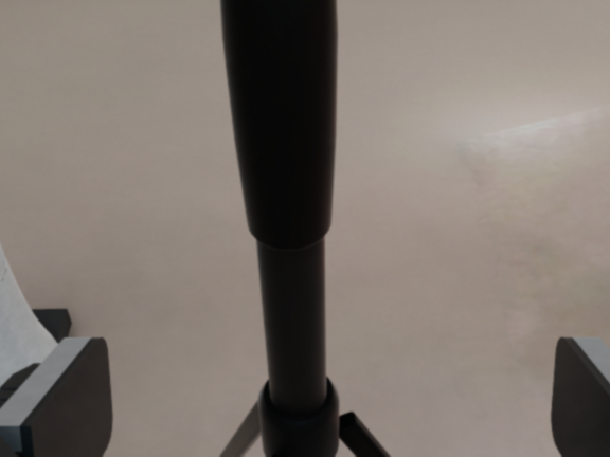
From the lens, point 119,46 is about 132 centimetres away.
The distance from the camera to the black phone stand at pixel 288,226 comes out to 26 centimetres.
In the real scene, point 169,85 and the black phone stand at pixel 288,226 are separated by 101 centimetres, point to point.
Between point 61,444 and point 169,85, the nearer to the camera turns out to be point 61,444.
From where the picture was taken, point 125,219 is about 98 centimetres away.
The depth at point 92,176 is 105 centimetres.
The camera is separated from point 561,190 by 100 centimetres.
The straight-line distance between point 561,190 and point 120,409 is 62 centimetres.
